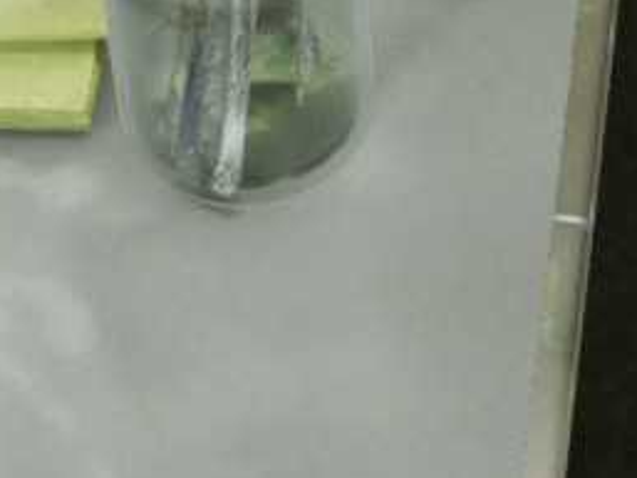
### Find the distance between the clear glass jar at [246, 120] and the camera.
1.27 m

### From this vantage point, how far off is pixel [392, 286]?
1.30 m

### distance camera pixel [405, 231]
1.31 m

